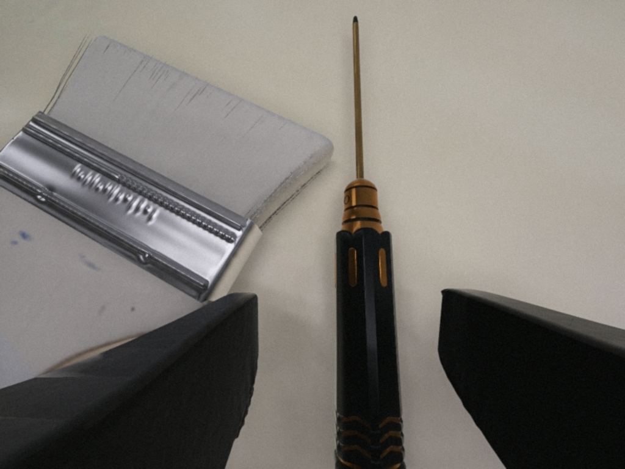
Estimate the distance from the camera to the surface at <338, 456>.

about 68 millimeters

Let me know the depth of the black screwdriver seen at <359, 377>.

about 69 millimeters

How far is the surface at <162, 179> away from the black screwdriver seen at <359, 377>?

about 85 millimeters

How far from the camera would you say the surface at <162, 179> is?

about 86 millimeters

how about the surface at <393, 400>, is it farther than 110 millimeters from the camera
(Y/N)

N

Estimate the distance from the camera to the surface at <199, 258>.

about 79 millimeters

